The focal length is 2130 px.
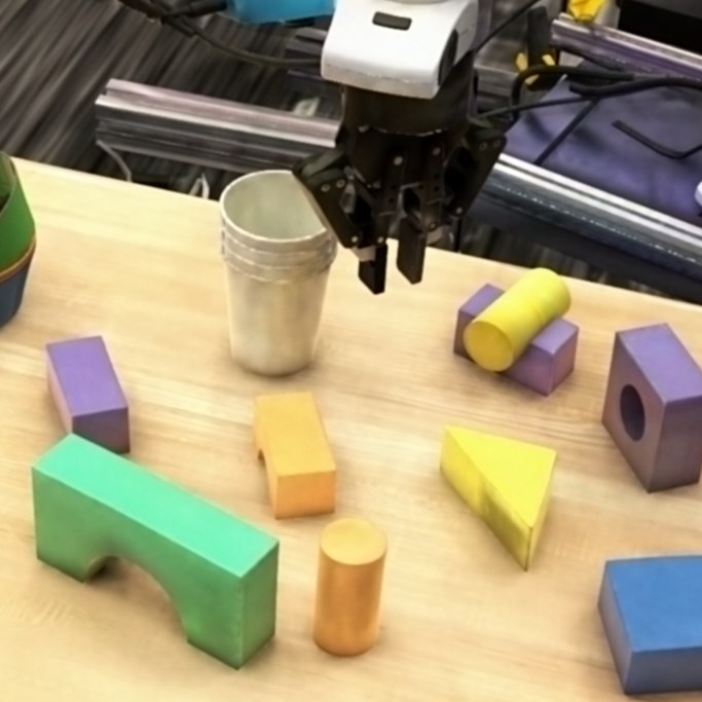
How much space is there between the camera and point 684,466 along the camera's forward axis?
135.1 cm

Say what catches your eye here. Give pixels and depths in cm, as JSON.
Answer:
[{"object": "blue block", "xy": [688, 637], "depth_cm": 120.3}, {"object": "orange arch block", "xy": [292, 426], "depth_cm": 132.9}, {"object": "purple block", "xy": [660, 370], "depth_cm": 133.2}, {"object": "yellow cylindrical block", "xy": [487, 340], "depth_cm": 140.9}, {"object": "large green arch block", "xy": [187, 554], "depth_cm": 118.7}]

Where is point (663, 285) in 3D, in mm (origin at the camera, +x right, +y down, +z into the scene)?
(258, -54, 1748)

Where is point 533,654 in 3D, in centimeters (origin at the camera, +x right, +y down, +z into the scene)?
(10.7, 17.8, 124.0)

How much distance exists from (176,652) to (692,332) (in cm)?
47.3

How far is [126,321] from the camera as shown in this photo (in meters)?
1.47

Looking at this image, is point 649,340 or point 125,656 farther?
point 649,340

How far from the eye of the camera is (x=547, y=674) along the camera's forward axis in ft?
4.03

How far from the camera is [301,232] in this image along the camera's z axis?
1.42 m

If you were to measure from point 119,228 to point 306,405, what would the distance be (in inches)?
10.89

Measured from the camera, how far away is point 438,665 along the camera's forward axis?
1229 mm

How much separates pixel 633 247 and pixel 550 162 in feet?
0.45

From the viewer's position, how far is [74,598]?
1.25m

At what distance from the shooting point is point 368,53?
44.26 inches

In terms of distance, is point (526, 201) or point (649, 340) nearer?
point (649, 340)

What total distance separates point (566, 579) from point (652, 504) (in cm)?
9.4

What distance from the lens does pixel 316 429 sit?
52.30 inches

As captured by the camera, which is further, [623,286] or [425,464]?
[623,286]
